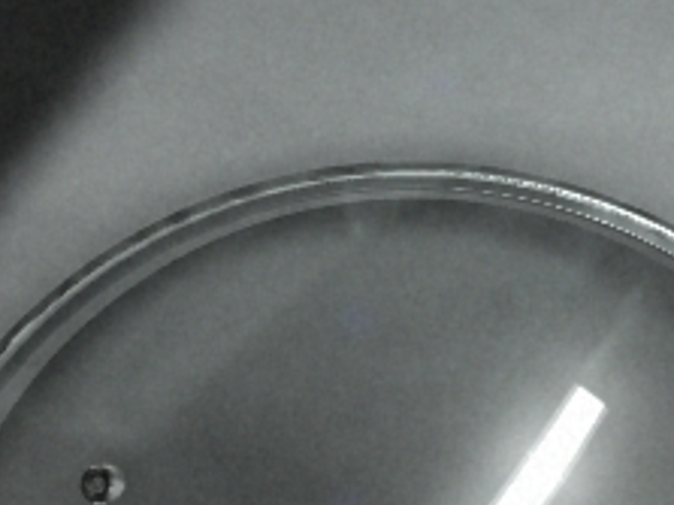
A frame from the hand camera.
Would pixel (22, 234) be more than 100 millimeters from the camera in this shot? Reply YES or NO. YES
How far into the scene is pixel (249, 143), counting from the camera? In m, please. 0.160 meters, roughly.
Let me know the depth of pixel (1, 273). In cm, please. Somewhere near 17.0 centimeters.
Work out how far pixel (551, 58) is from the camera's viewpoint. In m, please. The depth is 0.146 meters.
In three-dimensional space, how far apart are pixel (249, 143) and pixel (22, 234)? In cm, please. They're about 6.3 centimeters apart.
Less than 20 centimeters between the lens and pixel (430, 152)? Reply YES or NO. YES
